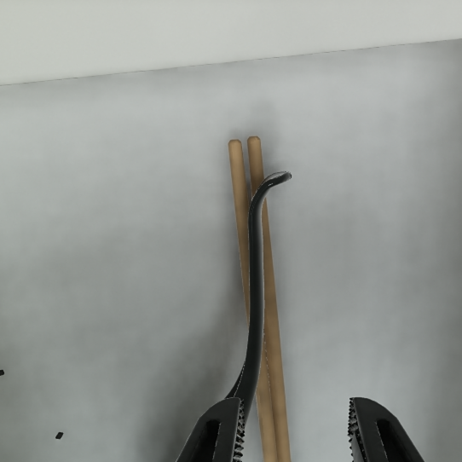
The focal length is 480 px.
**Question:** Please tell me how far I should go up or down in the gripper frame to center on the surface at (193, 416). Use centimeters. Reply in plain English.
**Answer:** The gripper's vertical error to the surface at (193, 416), expressed in its own frame, is 7.2 cm down.

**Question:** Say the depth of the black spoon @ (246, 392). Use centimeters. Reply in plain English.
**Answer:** 17.1 cm from the camera.

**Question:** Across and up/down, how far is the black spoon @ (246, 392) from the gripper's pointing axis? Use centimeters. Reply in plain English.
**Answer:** The sideways and vertical offset from the gripper's axis to the black spoon @ (246, 392) is 1.5 cm to the left and 4.1 cm down.

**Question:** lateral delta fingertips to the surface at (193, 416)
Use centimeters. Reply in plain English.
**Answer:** My estimate is 4.1 cm to the left.

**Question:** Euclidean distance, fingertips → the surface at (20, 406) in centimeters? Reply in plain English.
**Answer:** The fingertips are 12.2 cm from the surface at (20, 406).

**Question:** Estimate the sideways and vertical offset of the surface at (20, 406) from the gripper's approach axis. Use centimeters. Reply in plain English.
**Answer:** To line the gripper up with the surface at (20, 406) in its own frame, it should move 9.6 cm to the left and 4.5 cm down.

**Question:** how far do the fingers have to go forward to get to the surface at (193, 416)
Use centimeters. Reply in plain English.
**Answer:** It's 8.7 cm.

